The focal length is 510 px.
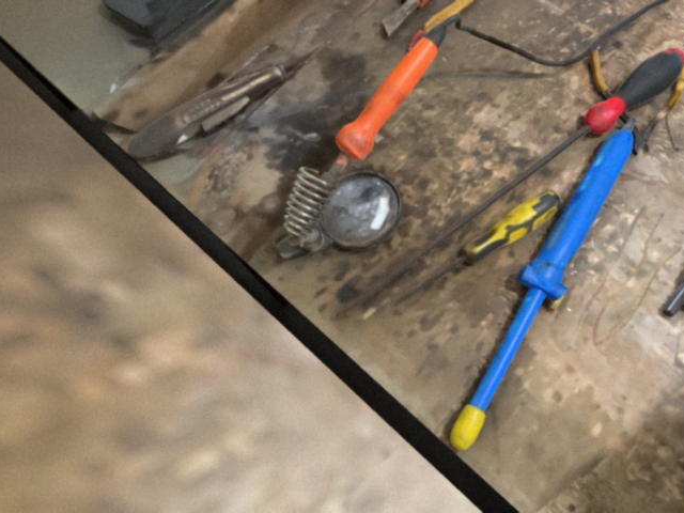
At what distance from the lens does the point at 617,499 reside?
38.8 cm

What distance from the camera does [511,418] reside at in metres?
0.415

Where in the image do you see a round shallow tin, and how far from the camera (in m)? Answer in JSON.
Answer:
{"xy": [374, 211], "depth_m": 0.476}

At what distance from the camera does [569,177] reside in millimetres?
476

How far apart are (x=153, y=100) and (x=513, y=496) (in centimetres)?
51.5

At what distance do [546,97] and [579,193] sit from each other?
0.120 m

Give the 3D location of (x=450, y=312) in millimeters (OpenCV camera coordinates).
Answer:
(96, 50, 447)

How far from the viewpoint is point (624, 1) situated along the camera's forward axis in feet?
1.754

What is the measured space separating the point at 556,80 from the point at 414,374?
329 mm

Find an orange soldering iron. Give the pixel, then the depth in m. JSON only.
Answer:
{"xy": [423, 53], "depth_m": 0.389}

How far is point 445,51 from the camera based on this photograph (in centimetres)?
53.8

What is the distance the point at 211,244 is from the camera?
1.360 metres

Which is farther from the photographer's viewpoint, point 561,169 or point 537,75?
point 537,75

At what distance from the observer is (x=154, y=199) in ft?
4.683

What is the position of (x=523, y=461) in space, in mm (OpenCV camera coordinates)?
(145, 164, 404)

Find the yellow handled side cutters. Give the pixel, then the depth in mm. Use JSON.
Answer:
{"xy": [642, 138], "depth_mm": 476}

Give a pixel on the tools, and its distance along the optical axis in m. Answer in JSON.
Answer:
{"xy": [190, 117], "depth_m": 0.530}

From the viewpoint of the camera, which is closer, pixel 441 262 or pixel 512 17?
pixel 441 262

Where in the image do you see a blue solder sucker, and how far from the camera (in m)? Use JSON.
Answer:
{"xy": [607, 165], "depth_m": 0.449}

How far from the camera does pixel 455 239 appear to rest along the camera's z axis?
0.468m

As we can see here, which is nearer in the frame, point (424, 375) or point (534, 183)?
point (424, 375)

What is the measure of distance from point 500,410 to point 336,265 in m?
0.190
